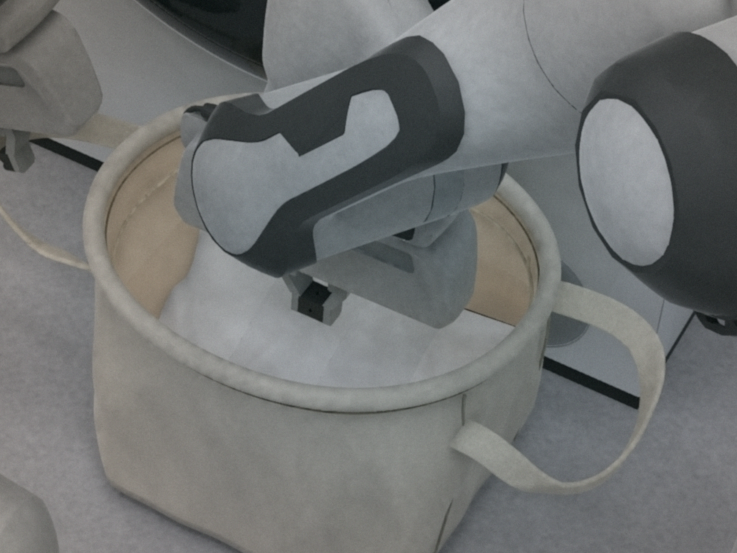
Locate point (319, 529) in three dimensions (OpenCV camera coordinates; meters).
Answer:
(-0.031, 0.162, 1.468)

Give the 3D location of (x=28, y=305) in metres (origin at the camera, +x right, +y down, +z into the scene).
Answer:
(-0.250, 0.021, 1.692)

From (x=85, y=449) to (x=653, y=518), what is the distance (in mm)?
399

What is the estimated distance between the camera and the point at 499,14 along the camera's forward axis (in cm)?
105.1

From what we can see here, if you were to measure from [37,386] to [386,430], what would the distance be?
1.157ft

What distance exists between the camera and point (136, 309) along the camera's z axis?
1.41m

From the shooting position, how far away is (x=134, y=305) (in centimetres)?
141.5

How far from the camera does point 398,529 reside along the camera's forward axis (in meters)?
1.45

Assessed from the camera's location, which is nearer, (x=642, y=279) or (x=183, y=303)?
(x=642, y=279)

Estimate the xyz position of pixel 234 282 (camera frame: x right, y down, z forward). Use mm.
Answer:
(-93, 4, 1589)

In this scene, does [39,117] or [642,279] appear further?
[39,117]

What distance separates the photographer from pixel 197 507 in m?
1.53

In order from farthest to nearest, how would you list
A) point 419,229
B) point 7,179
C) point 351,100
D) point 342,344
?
1. point 7,179
2. point 342,344
3. point 419,229
4. point 351,100

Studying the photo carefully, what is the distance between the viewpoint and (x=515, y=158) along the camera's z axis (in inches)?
42.99

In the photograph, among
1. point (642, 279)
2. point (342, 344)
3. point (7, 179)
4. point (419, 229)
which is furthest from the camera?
point (7, 179)

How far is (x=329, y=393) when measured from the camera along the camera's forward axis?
53.80 inches

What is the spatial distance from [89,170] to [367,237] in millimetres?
577

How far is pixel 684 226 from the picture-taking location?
866 millimetres

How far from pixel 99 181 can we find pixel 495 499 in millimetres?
355

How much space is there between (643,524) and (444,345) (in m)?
0.19

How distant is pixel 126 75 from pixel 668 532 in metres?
0.51

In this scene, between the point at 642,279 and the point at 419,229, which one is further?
the point at 419,229

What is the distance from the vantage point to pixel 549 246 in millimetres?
1458
